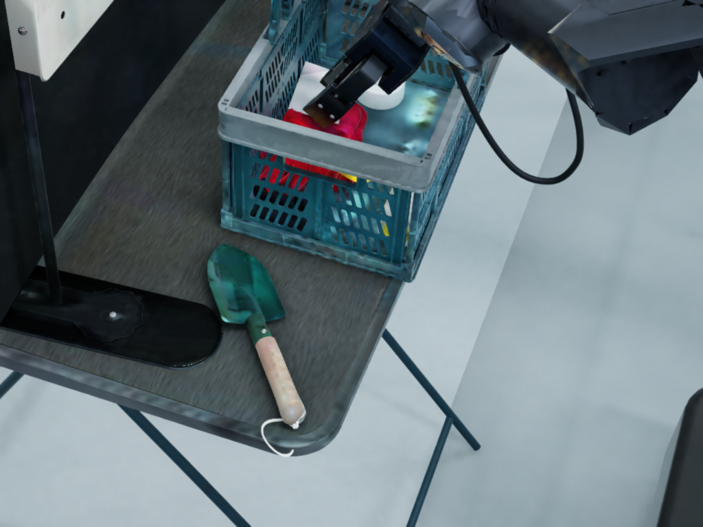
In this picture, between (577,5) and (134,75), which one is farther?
(134,75)

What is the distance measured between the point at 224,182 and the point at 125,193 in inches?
4.97

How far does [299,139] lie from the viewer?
1131mm

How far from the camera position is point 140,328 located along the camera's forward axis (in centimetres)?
114.9

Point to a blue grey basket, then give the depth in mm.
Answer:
(423, 118), 1377 mm

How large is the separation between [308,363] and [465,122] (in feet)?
1.10

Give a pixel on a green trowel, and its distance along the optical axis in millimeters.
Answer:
(248, 286), 1193 millimeters

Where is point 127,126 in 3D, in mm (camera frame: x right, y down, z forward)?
(-233, -142, 1325)

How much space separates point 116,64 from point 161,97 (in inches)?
5.22

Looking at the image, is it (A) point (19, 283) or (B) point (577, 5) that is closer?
(B) point (577, 5)

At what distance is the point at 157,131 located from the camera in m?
1.34

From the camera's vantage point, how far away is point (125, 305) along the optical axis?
1164 mm

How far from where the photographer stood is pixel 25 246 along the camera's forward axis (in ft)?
3.78

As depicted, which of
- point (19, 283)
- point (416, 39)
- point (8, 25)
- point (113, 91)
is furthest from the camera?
point (113, 91)

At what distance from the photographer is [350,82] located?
1.12m

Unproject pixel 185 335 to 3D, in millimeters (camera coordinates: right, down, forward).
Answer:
(-150, 64, 1147)

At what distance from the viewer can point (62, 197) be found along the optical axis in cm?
120.9

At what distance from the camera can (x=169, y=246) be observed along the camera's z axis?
1227 mm

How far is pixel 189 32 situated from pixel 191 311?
0.39m
